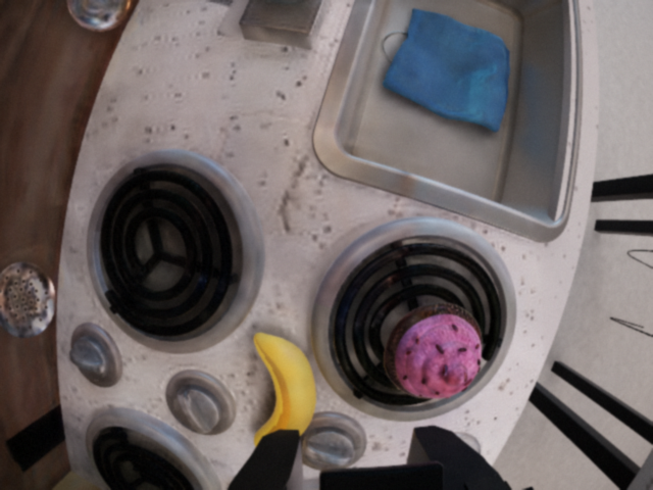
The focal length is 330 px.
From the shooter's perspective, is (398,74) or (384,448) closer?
(384,448)

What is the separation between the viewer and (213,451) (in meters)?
0.21

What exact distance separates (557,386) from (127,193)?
3.917 ft

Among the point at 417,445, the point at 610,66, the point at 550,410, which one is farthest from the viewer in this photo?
the point at 610,66

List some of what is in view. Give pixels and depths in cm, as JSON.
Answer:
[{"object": "pink cupcake", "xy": [441, 368], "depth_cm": 12.7}, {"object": "round silver utensil", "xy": [32, 277], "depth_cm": 16.1}, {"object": "yellow banana", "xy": [290, 404], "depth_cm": 17.4}, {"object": "stove knob", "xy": [193, 397], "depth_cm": 19.1}, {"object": "blue cloth", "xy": [473, 89], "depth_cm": 23.7}]

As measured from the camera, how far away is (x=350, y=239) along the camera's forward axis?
19.4 cm

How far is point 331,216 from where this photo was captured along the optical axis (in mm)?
193

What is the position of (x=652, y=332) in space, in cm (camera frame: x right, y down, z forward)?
(128.0, 34.3, 79.3)

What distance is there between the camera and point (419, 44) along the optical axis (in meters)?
0.24

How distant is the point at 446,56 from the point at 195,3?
0.21 meters

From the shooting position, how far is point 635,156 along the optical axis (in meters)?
0.75

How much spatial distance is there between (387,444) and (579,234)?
207 millimetres

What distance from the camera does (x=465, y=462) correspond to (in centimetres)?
7.4

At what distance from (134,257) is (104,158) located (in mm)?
83

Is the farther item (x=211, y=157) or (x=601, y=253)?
(x=601, y=253)

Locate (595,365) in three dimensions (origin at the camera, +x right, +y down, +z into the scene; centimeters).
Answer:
(92.9, 41.8, 80.6)

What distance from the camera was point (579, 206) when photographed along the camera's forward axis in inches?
7.40

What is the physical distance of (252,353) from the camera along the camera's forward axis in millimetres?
200
